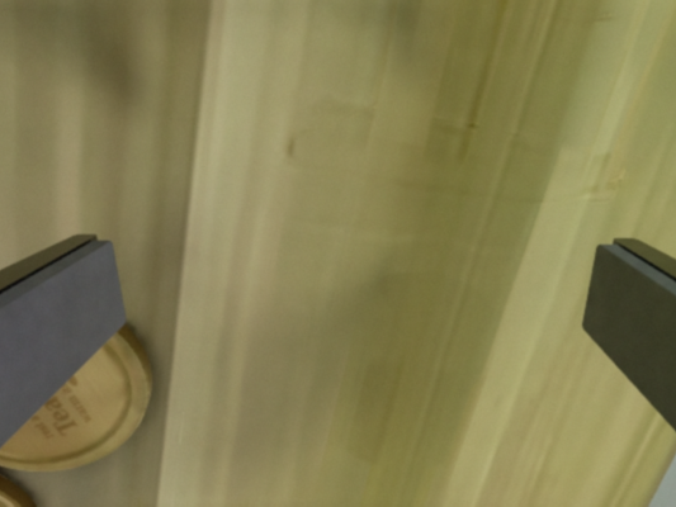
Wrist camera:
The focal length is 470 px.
Operator: Let me know the depth of the spot at pixel (171, 292). Report lengths in inches.
Robot: about 7.2 in
Operator: What distance separates the spot at pixel (171, 292) from the spot at pixel (459, 56) in inches?
Robot: about 5.5 in
Operator: distance camera the spot at pixel (572, 124)
Report lengths in inches.
Robot: about 7.3 in
Operator: What's the depth to the spot at pixel (108, 236) in inches?
Robot: about 6.8 in
Operator: Distance of the spot at pixel (455, 108) from the lens in inches?
Robot: about 7.0 in
Operator: How far is the spot at pixel (459, 56) from me, looking through this camera in inches?
Robot: about 6.7 in
Operator: Can you tell if the spot at pixel (270, 276) is more than 12 in away from the camera? Yes or no?
Robot: no
